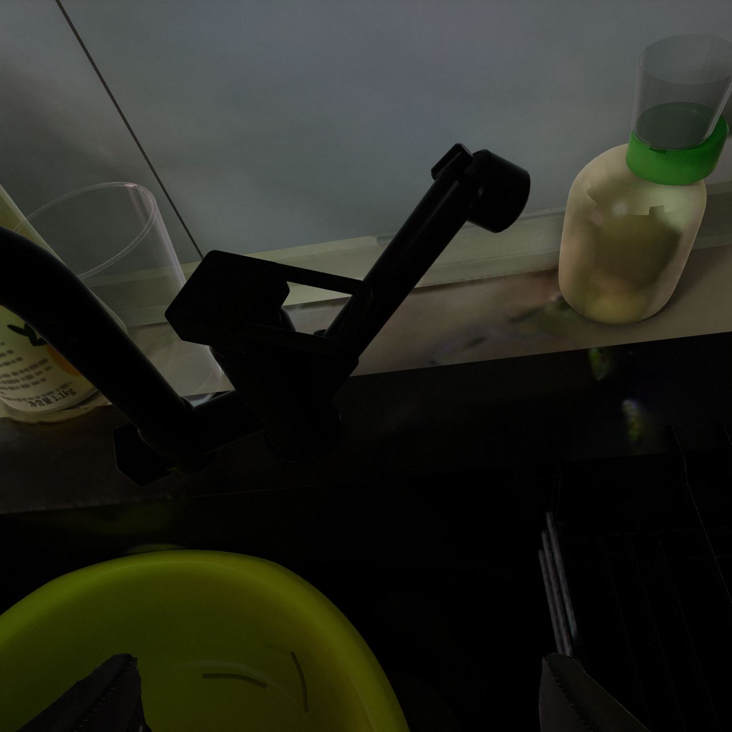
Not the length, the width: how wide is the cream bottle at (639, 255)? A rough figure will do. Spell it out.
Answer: seven centimetres
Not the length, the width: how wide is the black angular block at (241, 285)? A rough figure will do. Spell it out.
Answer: four centimetres
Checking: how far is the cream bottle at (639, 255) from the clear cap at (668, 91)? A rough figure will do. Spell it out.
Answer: eight centimetres
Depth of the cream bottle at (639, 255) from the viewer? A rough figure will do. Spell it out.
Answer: thirty centimetres
